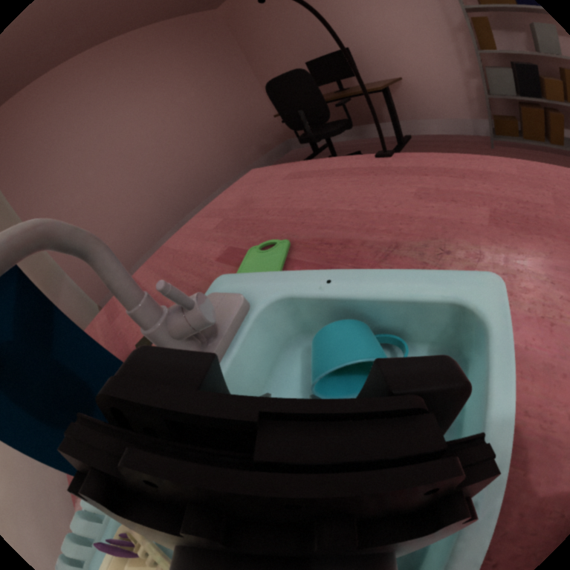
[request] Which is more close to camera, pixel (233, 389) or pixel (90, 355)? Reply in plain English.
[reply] That's pixel (90, 355).
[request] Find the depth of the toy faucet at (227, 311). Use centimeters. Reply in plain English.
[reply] 21.0 cm, roughly.
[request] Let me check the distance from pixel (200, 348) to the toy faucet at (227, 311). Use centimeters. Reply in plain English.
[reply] 3.8 cm or so.
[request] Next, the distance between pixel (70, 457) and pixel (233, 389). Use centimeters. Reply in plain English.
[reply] Approximately 16.4 cm.
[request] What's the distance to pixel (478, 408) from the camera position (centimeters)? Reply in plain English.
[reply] I'd say 10.2 cm.
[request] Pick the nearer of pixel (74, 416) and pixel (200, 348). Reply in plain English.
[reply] Pixel (74, 416) is closest.
